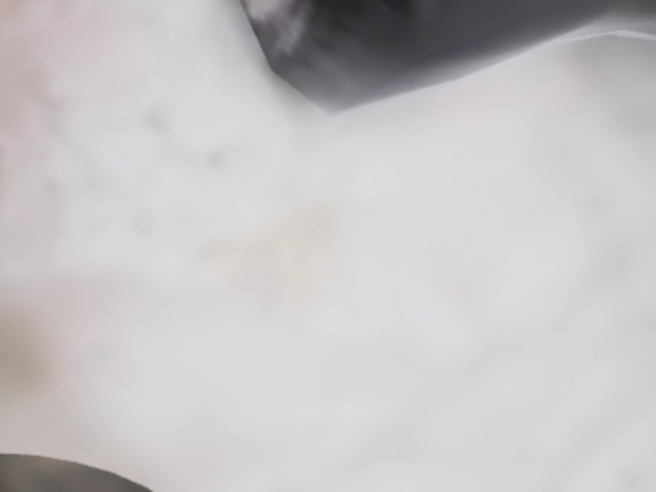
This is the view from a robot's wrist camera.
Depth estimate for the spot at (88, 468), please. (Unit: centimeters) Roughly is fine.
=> 13 centimeters, roughly.
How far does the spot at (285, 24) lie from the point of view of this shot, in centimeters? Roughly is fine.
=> The depth is 21 centimeters.
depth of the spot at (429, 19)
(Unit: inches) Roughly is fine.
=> I'd estimate 7 inches.
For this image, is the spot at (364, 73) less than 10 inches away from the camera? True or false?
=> true
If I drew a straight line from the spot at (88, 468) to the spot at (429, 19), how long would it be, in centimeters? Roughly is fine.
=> ~9 centimeters
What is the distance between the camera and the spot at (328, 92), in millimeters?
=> Roughly 216 millimeters.
